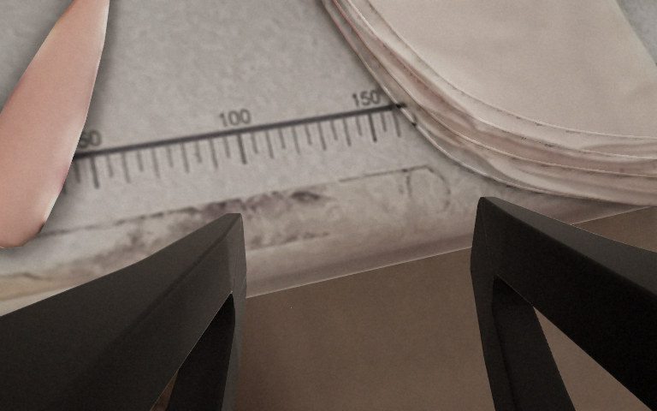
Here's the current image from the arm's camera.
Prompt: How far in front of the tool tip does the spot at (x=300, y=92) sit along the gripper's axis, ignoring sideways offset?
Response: Around 0.139 m

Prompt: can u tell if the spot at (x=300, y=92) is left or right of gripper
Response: Left

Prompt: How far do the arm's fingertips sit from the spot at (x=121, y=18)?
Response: Around 0.160 m

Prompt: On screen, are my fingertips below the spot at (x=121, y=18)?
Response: Yes

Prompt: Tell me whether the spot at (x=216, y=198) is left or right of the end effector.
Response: Left

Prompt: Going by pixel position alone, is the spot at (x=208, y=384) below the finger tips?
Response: Yes

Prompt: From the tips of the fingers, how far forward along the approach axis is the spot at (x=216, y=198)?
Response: Around 0.106 m

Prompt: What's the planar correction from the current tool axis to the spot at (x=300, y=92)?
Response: Left 0.015 m, down 0.027 m

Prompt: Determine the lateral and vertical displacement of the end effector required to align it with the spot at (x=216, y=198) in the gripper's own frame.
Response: Left 0.044 m, down 0.054 m

